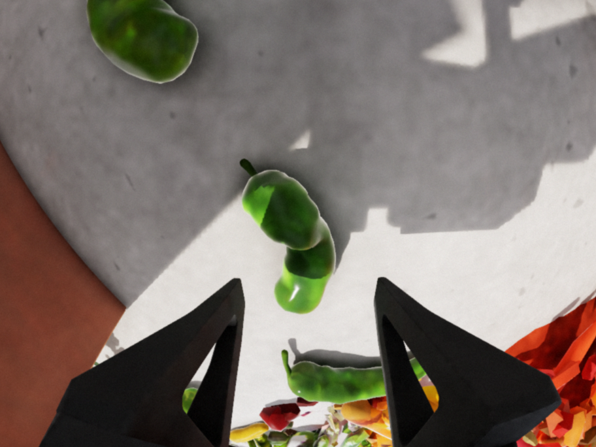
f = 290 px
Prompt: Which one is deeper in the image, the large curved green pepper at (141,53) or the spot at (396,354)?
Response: the spot at (396,354)

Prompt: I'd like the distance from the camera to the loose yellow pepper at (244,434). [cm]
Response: 24.5cm

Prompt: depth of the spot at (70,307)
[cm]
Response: 12.7cm

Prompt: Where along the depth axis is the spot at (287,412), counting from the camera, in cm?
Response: 20.9cm

